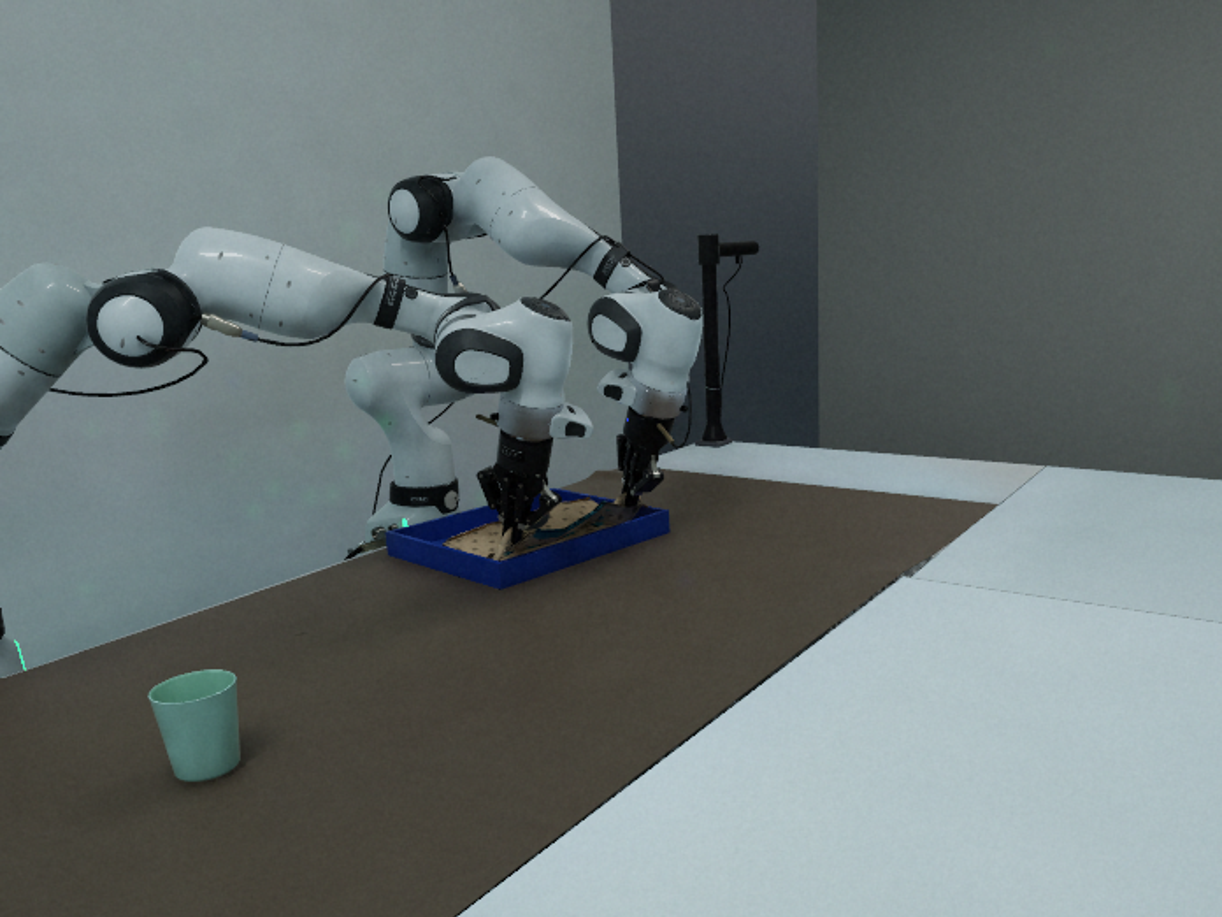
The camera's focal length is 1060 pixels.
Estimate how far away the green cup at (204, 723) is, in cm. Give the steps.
Actual span ≈ 10.6 cm
Edge pixels: (187, 672), (221, 774)
Span in pixels = √((221 − 187)² + (774 − 672)²) = 108 px
Distance from the camera = focal length × actual span ÷ span in pixels = 1060 × 10.6 ÷ 108 = 104.0 cm
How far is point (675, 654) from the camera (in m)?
1.243
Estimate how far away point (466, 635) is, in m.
1.331
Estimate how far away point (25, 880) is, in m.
0.842
